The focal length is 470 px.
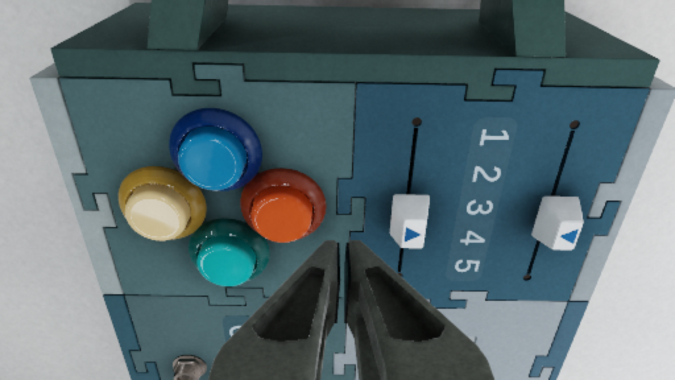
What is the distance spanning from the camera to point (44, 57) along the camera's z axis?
0.772 feet

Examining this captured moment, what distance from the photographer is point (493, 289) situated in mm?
209

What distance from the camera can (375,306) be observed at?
4.49 inches

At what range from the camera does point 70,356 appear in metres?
0.356

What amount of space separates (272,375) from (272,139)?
9.6 centimetres

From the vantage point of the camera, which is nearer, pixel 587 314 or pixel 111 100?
pixel 111 100

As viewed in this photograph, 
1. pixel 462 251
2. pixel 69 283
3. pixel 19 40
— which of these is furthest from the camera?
pixel 69 283

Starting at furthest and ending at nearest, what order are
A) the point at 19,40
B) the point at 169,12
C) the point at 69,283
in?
the point at 69,283, the point at 19,40, the point at 169,12

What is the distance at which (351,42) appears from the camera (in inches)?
6.49

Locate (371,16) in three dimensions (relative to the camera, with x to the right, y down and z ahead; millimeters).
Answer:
(14, -74, 201)

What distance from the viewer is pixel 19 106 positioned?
24.9 centimetres

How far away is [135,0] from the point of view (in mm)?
221

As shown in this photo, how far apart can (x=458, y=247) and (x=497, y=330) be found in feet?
0.185

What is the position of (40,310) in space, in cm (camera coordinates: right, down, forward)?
(-20.8, 8.4, 33.0)

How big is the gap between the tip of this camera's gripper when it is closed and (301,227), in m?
0.029

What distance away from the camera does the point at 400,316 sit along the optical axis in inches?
4.70

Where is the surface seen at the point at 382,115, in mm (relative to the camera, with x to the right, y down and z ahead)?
(16, -26, 165)

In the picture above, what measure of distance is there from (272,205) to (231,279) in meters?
0.041

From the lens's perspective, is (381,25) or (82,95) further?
(381,25)

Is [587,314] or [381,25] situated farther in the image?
[587,314]

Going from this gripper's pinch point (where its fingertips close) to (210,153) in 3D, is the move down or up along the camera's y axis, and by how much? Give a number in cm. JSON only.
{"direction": "up", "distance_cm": 3.6}

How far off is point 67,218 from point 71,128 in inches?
5.67

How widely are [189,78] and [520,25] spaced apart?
0.357 feet

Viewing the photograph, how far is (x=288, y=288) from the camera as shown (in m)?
0.123

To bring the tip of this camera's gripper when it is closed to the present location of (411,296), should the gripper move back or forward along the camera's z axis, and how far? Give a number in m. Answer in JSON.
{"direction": "back", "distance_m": 0.036}

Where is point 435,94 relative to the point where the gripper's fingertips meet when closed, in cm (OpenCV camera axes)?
(3.2, -5.6, 0.6)

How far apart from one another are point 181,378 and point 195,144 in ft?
0.436
